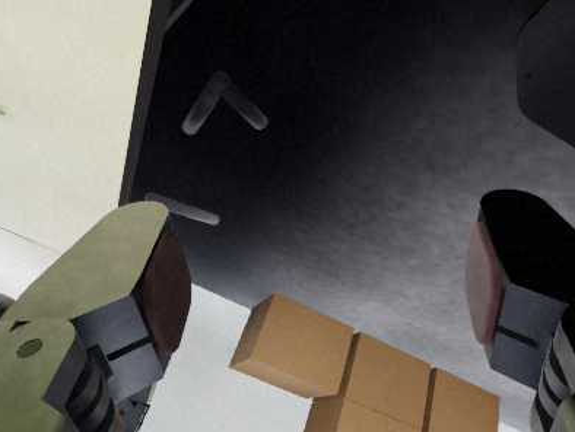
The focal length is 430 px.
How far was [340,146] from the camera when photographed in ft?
4.537

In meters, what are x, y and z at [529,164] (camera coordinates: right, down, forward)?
(0.692, -0.150, 1.165)

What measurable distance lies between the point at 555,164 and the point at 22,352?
1.320m

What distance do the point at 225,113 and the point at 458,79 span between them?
0.752m

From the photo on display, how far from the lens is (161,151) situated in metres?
1.765

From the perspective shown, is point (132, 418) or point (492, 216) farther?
point (132, 418)

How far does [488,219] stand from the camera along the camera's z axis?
0.123 meters

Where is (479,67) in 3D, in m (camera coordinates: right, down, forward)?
(0.462, -0.358, 0.982)

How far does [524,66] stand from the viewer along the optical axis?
677 millimetres

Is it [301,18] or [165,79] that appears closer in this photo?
[301,18]

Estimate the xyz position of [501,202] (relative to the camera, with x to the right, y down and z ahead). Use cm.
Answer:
(6.7, -0.4, 12.9)

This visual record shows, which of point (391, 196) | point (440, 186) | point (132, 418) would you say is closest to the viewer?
point (132, 418)

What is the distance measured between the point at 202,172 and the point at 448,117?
40.34 inches

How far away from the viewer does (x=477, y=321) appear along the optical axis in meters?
0.122

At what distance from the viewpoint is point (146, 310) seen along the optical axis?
0.121 meters

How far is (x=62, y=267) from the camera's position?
12.6cm

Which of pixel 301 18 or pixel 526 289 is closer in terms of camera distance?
pixel 526 289

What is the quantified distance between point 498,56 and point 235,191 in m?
1.160

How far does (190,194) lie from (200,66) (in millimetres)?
770

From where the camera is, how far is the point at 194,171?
1806mm

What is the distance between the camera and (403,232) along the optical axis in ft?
5.450

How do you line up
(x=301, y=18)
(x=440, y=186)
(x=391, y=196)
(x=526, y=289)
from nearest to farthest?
(x=526, y=289) → (x=301, y=18) → (x=440, y=186) → (x=391, y=196)

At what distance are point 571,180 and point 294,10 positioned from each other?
899mm
